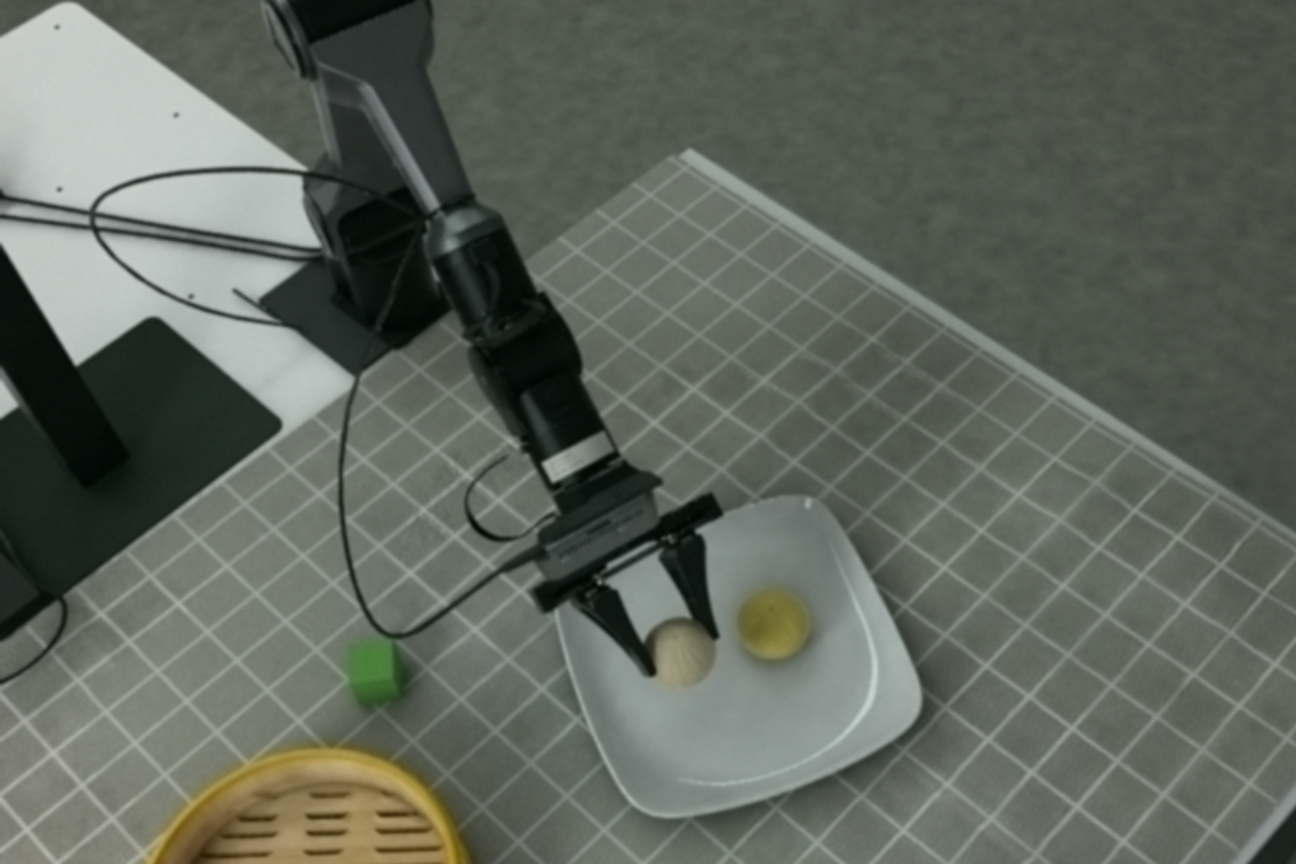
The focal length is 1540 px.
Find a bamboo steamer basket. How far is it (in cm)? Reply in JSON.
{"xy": [308, 786], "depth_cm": 109.7}
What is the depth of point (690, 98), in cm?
265.3
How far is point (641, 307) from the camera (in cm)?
136.9
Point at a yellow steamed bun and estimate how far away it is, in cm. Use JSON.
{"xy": [773, 616], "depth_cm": 112.9}
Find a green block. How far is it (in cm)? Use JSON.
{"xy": [371, 667], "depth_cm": 113.8}
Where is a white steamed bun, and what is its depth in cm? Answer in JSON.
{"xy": [678, 639], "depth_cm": 106.1}
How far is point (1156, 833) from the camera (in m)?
1.067
